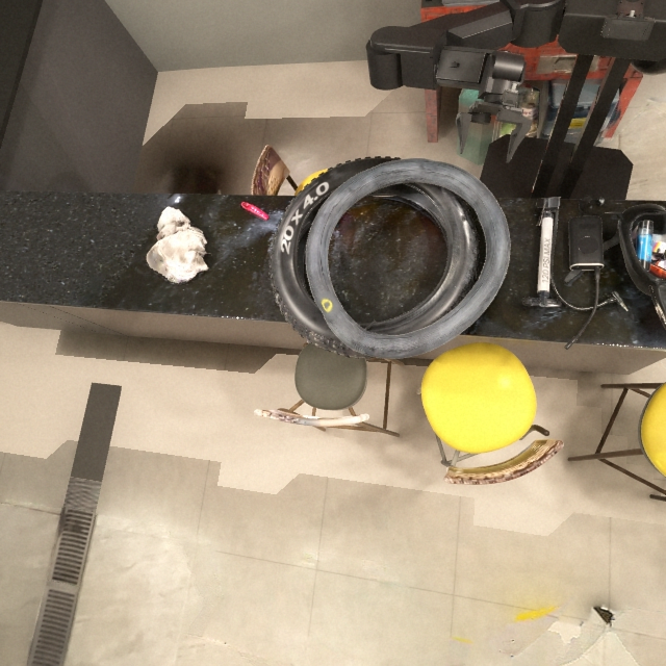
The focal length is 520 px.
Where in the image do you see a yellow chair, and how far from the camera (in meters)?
(652,452), 1.506 meters

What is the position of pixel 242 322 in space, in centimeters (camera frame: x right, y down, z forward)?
(-36.7, -4.5, 211.3)

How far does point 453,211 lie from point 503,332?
346 millimetres

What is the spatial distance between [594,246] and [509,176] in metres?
1.09

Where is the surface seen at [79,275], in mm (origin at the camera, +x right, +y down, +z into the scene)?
(-827, -189, 1691)

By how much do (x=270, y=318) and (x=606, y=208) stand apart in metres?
0.97

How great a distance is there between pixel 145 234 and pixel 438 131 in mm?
1696

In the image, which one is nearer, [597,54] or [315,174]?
[597,54]

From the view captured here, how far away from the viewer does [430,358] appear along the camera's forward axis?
241.6 cm

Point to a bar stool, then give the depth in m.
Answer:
[343, 387], 1.719 m

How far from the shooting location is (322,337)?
1.36 metres

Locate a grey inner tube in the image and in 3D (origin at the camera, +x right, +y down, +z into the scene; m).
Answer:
(353, 332), at (0.050, -0.001, 1.283)

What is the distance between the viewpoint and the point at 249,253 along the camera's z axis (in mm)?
1580

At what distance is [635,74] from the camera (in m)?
2.07

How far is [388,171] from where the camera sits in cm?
136.9

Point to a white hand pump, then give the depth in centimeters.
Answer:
(545, 252), 135.2 centimeters

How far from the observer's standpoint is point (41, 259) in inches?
68.42

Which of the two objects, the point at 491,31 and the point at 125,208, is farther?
the point at 125,208

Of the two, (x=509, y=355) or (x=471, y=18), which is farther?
(x=509, y=355)

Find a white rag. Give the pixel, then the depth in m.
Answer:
(185, 247), 1.577 m

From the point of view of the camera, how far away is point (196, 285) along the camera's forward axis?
159.2cm

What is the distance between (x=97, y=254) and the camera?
169.5 centimetres
